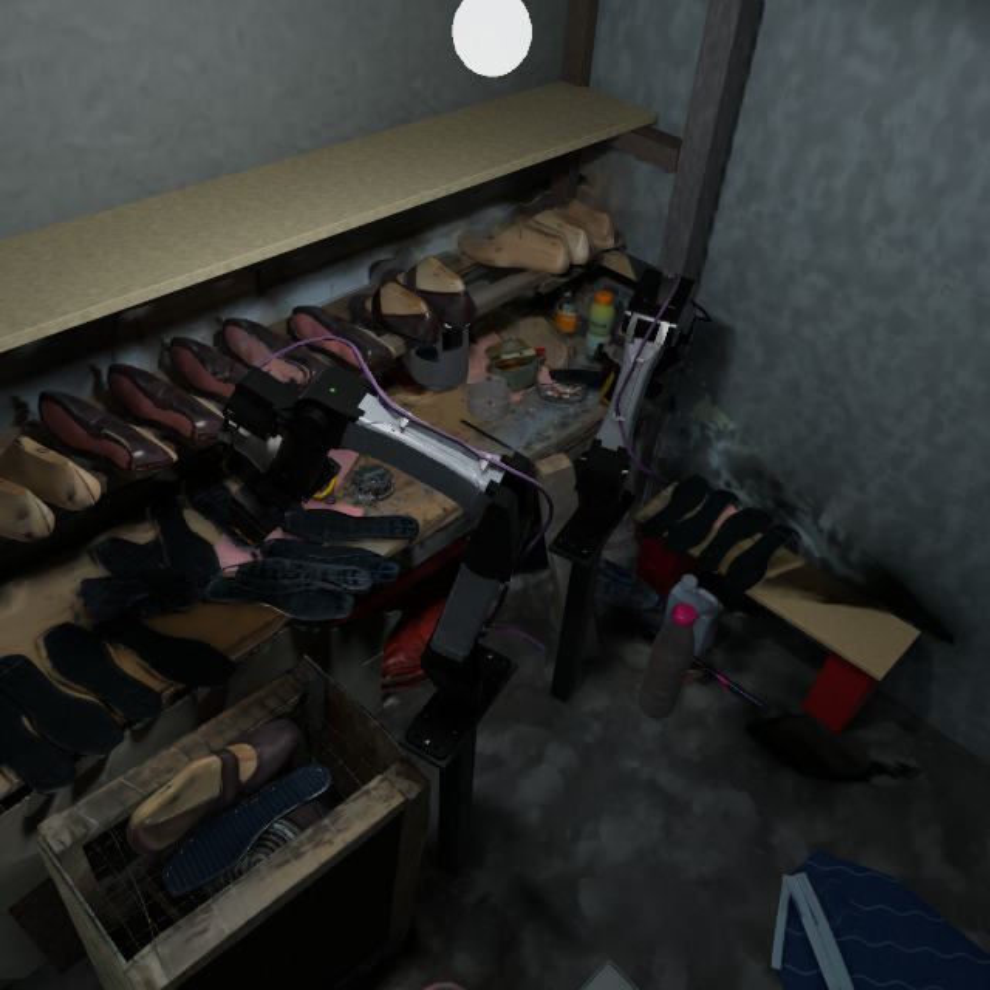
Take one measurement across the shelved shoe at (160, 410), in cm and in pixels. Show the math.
True size ≈ 7.5 cm
Edges: (152, 428), (173, 385)
Size in the image = √((173 - 152)² + (428 - 385)²) = 48 px
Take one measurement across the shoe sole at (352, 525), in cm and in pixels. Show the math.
True size ≈ 24.3 cm
Edges: (281, 525), (419, 525)
Size in the image = 419 - 281 = 138 px
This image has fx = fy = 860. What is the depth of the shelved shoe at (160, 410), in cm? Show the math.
Depth = focal length × true size / size in the image = 860 × 7.5 / 48 = 134.4 cm
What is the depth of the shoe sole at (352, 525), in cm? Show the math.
Depth = focal length × true size / size in the image = 860 × 24.3 / 138 = 151.4 cm
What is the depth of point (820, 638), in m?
1.767
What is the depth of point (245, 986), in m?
1.233
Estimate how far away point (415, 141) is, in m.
1.558
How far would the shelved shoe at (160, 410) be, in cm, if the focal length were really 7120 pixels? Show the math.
Depth = focal length × true size / size in the image = 7120 × 7.5 / 48 = 1112.5 cm
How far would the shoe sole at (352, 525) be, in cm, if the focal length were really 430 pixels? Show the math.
Depth = focal length × true size / size in the image = 430 × 24.3 / 138 = 75.7 cm
